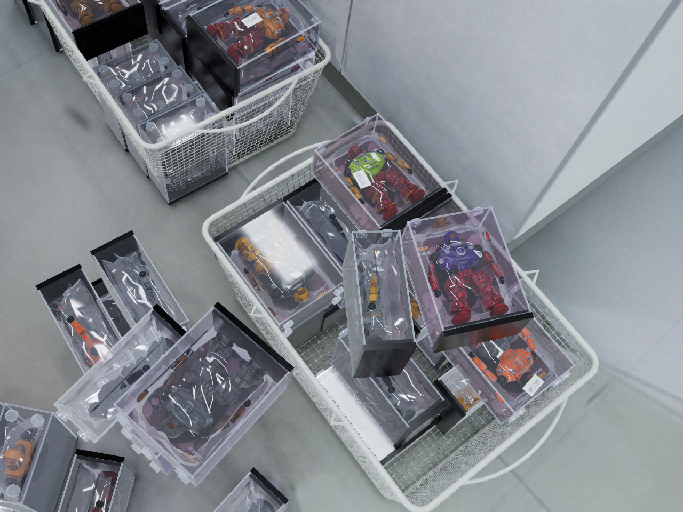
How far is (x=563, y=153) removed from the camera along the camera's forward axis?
0.680 metres

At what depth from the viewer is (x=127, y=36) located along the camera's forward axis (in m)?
0.886

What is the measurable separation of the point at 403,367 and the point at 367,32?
0.364 metres

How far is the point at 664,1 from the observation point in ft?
1.684

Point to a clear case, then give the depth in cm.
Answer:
(485, 276), 69.4 cm

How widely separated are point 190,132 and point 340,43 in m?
0.212

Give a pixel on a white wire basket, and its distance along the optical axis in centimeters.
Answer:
[236, 284], 79.3 centimeters

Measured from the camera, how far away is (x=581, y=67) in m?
0.605

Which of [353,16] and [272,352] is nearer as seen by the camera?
[272,352]

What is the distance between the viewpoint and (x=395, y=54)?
808mm

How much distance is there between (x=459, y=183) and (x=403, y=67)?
0.140 meters

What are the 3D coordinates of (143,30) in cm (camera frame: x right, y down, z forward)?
(-23.0, -26.3, 89.4)

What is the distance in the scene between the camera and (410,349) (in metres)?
0.667

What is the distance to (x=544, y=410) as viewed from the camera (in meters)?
0.718

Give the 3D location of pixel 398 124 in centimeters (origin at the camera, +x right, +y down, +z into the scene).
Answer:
(6.5, -15.1, 88.3)

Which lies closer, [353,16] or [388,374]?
[388,374]

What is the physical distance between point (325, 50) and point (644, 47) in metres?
0.401

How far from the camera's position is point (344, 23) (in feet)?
2.808

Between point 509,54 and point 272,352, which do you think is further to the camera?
point 509,54
